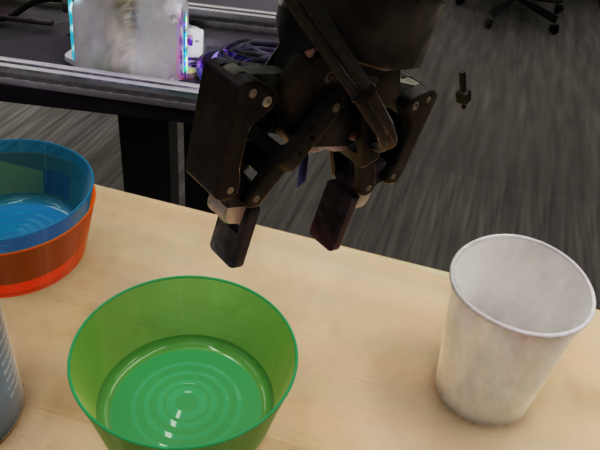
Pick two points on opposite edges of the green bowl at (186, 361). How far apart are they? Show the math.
True size ≈ 12.2 cm
Opposite edges: (67, 362), (298, 362)
Apparent size = 298 − 67 = 231 px
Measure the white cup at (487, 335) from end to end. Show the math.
True size ≈ 11.0 cm
Opposite edges: (442, 398), (553, 246)
Apparent size = √((553 − 442)² + (398 − 246)²) = 188 px
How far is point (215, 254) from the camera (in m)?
0.494
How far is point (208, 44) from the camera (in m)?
0.986
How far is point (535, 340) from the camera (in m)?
0.335
